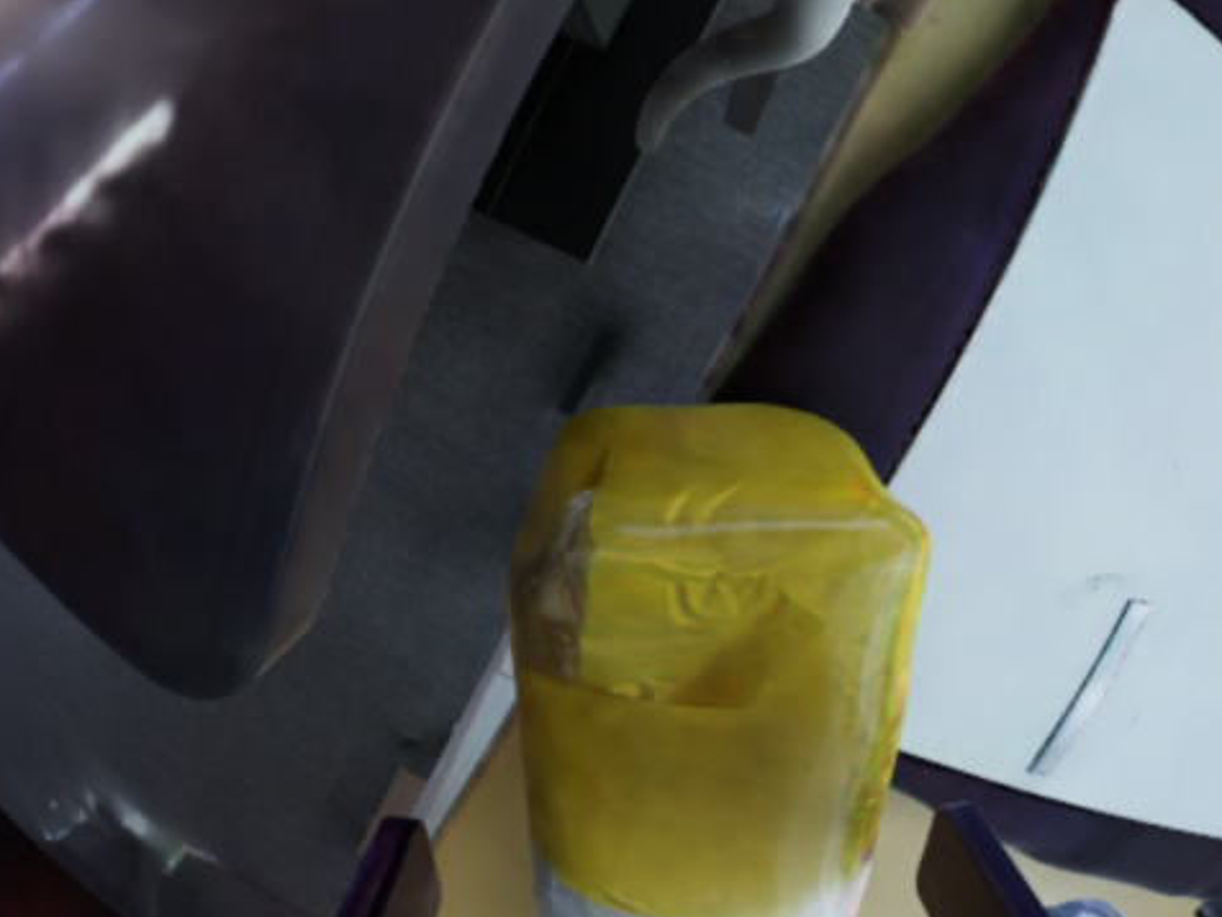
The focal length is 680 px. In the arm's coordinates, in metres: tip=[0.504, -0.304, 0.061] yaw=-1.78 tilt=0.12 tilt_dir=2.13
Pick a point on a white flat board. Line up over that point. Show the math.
White flat board: at (1128, 384)
Where the gripper would land: (683, 689)
Gap right in the picture ≈ 0.102 m
Gap up in the picture ≈ 0.074 m
Picture right, in the arm's axes = (cos(yaw), sin(yaw)) = (cos(-1.78), sin(-1.78)) = (-0.208, -0.978)
Picture up, in the arm's axes = (-sin(yaw), cos(yaw)) = (0.978, -0.208)
Move = gap right * picture right + gap up * picture up = 0.102 * (-0.208, -0.978) + 0.074 * (0.978, -0.208) = (0.051, -0.115) m
Target = tip + move = (0.504, -0.304) + (0.051, -0.115) = (0.555, -0.419) m
Length of the move = sqrt(0.051^2 + (-0.115)^2) = 0.126 m
Lined up before moving (within 0.02 m)? 0.126 >= 0.02, so no
